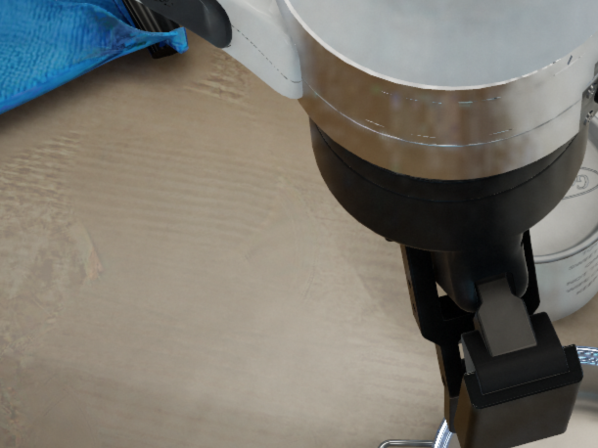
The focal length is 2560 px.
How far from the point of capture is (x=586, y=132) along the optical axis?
2.203 ft

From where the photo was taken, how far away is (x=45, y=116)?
95.2 cm

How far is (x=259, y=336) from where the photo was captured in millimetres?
909

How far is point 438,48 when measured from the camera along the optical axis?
0.57m

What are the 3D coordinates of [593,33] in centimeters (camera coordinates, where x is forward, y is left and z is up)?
(58.7, -6.8, 4.4)

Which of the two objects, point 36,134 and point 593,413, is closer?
point 593,413

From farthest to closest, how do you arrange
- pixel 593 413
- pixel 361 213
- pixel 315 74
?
pixel 593 413 → pixel 361 213 → pixel 315 74

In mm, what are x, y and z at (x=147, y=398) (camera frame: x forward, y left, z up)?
(901, 53, -61)

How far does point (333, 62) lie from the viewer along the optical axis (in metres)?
0.59

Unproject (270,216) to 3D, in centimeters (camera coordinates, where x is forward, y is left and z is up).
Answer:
(93.0, 1.0, 0.3)

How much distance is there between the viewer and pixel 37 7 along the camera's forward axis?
952mm

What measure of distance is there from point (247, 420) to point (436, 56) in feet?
1.12

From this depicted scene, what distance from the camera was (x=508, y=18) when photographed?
56.6 centimetres

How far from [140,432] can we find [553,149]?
309mm

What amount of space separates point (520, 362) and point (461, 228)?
0.148 feet

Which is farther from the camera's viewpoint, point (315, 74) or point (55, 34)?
point (55, 34)

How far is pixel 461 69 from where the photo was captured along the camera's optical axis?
0.58m

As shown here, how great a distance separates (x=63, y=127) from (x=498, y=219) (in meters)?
0.32

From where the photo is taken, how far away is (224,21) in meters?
0.62

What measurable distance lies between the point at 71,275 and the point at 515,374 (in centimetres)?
27.9

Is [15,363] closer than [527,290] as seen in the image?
No

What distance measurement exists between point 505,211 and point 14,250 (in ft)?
1.02

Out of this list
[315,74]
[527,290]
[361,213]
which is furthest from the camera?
[527,290]
